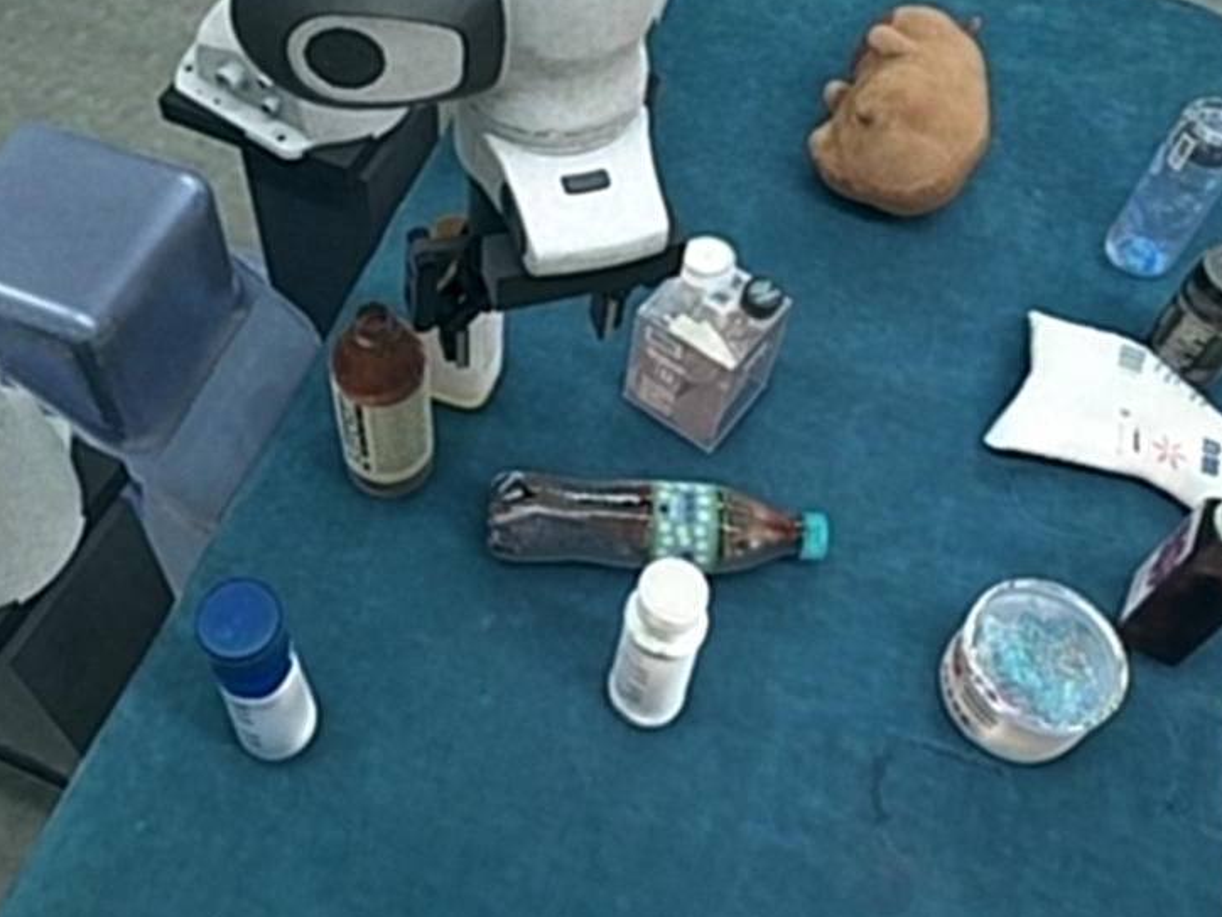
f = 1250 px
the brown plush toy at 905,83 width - 15 centimetres.
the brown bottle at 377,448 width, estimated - 6 centimetres.
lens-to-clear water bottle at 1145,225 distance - 104 centimetres.
